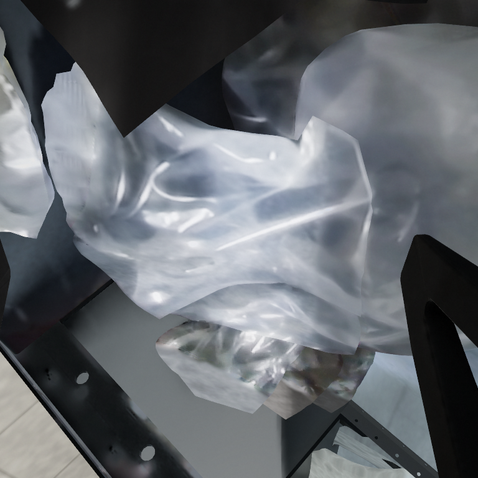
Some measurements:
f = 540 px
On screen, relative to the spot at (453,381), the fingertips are higher.
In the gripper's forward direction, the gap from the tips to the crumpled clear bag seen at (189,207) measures 0.096 m.
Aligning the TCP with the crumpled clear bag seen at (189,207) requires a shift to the left.
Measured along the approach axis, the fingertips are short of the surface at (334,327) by 0.138 m.
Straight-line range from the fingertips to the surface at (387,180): 0.176 m.
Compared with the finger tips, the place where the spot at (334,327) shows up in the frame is lower.
